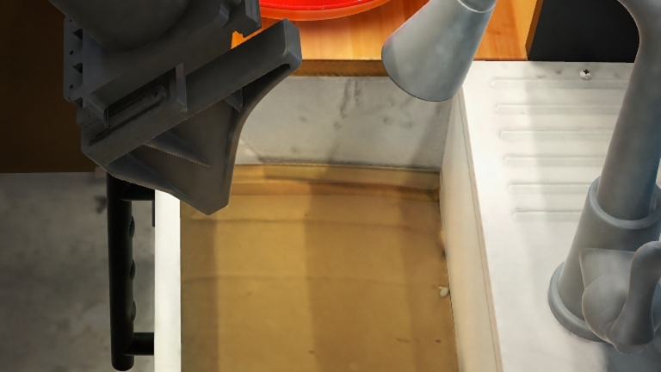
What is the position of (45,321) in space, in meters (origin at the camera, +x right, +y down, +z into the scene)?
(-0.236, 0.112, 1.618)

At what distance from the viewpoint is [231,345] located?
1008 mm

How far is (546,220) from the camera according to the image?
37.95 inches

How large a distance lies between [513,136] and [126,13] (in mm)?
294

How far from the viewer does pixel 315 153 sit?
3.551 ft

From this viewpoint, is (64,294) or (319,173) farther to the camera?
(64,294)

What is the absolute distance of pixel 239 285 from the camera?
3.402 ft

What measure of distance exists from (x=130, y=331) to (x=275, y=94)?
0.961 feet

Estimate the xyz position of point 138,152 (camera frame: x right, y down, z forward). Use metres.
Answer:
(-0.081, -0.014, 0.824)

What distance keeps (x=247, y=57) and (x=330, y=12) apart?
25.8 centimetres

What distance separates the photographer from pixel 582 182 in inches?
38.62

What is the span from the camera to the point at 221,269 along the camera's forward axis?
3.420 feet

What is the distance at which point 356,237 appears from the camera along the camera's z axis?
1.071 meters

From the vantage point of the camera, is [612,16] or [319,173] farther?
[319,173]

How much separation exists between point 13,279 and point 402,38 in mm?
880

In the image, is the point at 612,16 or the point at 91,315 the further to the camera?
the point at 91,315

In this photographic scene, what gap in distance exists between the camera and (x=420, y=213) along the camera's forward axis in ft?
3.578

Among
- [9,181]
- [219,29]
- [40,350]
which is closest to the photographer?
[219,29]

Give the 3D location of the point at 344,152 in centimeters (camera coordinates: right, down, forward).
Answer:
(0.8, -1.8, 108.3)

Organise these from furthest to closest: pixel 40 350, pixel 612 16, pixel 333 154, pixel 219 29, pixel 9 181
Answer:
pixel 9 181, pixel 40 350, pixel 333 154, pixel 612 16, pixel 219 29

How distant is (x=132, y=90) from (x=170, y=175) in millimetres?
62

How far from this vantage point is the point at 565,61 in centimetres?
103.8

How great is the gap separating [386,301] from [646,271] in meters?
0.250
